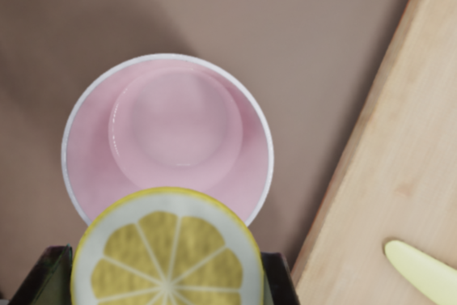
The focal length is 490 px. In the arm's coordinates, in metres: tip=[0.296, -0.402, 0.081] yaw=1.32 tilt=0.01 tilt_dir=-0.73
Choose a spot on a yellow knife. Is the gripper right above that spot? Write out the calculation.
Yellow knife: at (415, 263)
Spot straight below the gripper: (179, 213)
Gap right in the picture ≈ 0.116 m
Gap up in the picture ≈ -0.036 m
Picture right, in the arm's axes = (cos(yaw), sin(yaw)) = (cos(1.32), sin(1.32)) = (0.248, 0.969)
Picture up, in the arm's axes = (-sin(yaw), cos(yaw)) = (-0.969, 0.248)
Move = gap right × picture right + gap up × picture up = 0.116 × (0.248, 0.969) + (-0.036) × (-0.969, 0.248) = (0.064, 0.103) m
New position = tip + move = (0.296, -0.402) + (0.064, 0.103) = (0.360, -0.299) m
Distance to move = √(0.064² + 0.103²) = 0.121 m
Lined up (within 0.02 m)? 0.121 ≥ 0.02, so no
